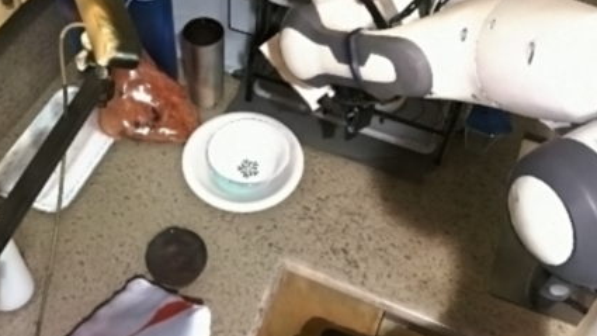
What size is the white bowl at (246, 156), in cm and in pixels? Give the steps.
Physical span ≈ 13.7 cm
Edge pixels: (223, 177), (275, 126)
Span in the image = √((275 − 223)² + (177 − 126)²) = 73 px
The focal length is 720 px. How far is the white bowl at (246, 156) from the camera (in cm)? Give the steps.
Depth = focal length × physical span ÷ span in the image = 720 × 13.7 ÷ 73 = 135.1 cm
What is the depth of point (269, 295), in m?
1.225
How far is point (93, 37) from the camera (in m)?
0.704
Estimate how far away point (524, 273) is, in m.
1.435
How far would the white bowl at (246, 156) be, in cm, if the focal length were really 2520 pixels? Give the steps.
Depth = focal length × physical span ÷ span in the image = 2520 × 13.7 ÷ 73 = 472.9 cm
